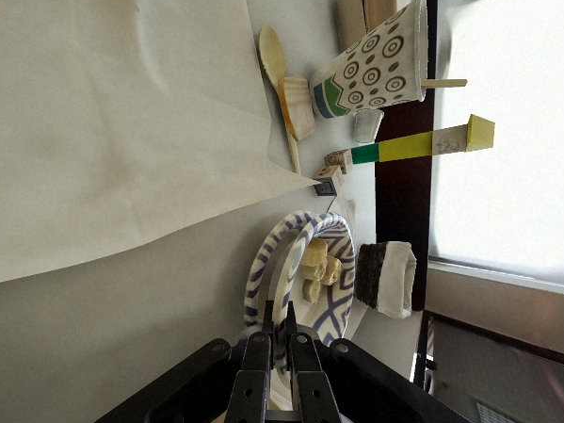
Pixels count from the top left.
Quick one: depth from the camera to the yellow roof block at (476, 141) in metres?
0.200
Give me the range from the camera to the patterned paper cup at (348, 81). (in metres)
0.201
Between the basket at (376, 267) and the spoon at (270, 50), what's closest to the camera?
spoon
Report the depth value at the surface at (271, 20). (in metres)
0.184
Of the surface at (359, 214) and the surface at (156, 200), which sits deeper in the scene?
surface at (359, 214)
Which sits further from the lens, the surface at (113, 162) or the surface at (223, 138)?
surface at (223, 138)
